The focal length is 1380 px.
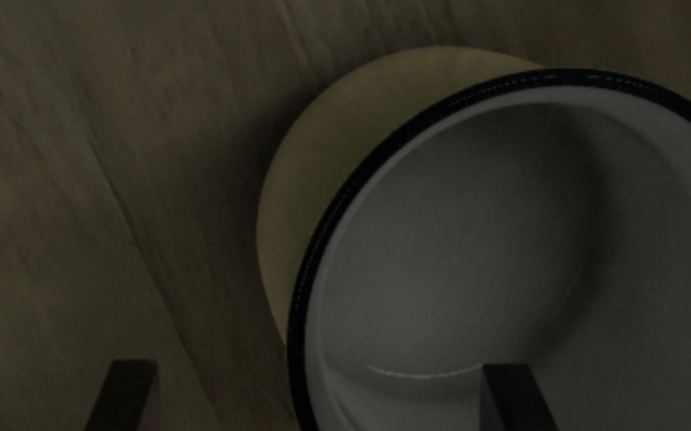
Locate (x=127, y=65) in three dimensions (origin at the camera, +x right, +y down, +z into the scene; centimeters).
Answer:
(-4.9, -3.4, 30.8)

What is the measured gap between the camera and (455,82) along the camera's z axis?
264 mm

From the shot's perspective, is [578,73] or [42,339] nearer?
[578,73]

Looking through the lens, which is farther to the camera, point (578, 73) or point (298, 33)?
point (298, 33)

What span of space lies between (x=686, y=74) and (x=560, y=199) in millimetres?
45

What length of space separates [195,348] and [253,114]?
5.8 centimetres

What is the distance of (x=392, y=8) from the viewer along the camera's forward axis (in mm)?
317

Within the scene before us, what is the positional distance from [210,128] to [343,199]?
0.289ft

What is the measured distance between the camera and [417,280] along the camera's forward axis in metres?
0.322

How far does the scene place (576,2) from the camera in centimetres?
32.6

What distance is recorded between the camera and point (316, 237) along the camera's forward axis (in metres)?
0.236

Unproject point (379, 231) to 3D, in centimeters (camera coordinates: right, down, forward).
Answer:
(0.8, 0.4, 31.8)

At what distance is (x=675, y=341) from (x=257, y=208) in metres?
0.100

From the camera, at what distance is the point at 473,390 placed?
0.328 m

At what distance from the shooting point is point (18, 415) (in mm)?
323

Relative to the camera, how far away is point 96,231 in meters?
0.316

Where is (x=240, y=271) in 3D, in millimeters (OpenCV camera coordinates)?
(-25, 13, 325)

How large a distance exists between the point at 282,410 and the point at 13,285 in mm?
71

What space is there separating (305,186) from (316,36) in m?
0.056

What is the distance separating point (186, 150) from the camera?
31.6cm
